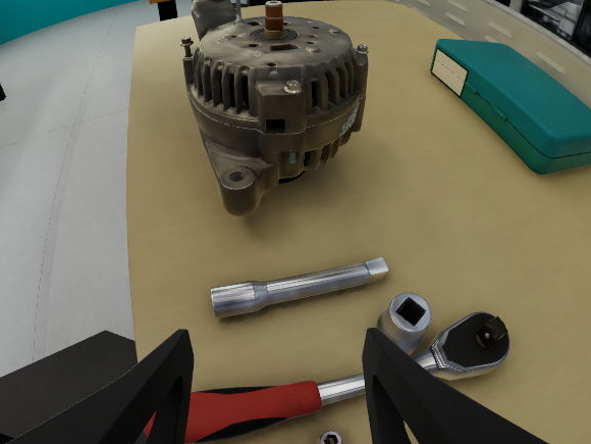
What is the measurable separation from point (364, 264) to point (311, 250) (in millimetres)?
45

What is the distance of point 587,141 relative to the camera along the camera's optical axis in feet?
1.06

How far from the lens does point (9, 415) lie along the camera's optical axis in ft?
1.82

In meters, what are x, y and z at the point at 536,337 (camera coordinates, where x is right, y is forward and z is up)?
(0.186, 0.225, -0.087)

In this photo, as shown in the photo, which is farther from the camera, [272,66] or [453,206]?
[453,206]

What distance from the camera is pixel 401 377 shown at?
0.244 feet

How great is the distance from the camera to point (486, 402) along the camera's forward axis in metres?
0.20

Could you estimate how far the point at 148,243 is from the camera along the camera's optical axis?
275 mm

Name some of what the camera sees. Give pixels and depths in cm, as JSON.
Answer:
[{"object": "teal container", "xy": [501, 96], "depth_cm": 36.5}, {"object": "grey alternator", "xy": [256, 171], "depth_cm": 24.6}, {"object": "alternator housing", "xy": [313, 50], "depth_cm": 22.2}, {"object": "long silver extension bar", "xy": [266, 293], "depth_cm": 23.1}]

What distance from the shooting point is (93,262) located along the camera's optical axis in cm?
112.5

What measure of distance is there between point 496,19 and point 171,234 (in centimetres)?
73.8

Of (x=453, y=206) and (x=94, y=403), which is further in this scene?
(x=453, y=206)

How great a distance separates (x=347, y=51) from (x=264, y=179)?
10.9cm

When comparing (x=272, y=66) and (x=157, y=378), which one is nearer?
(x=157, y=378)

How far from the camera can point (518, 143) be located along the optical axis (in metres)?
0.36

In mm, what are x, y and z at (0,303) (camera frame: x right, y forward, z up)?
(-1069, 984, -294)

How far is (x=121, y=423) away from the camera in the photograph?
56 mm

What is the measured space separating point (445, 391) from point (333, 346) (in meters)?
0.17
